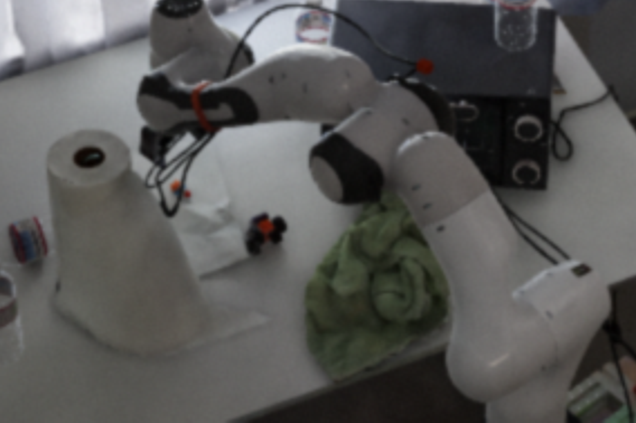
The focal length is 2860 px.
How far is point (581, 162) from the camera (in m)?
4.599
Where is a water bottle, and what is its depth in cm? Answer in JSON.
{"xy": [518, 23], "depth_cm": 444.9}
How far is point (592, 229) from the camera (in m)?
4.496
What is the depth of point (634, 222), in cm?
450.9
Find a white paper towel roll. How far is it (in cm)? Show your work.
Position in the image: (117, 236)
Edge pixels: (63, 312), (172, 223)
Size in the image = √((172 − 63)² + (312 − 223)²) = 141 px
Actual size ≈ 22.2 cm
Depth = focal length × actual size ÷ size in the image = 2860 × 22.2 ÷ 141 = 450.3 cm
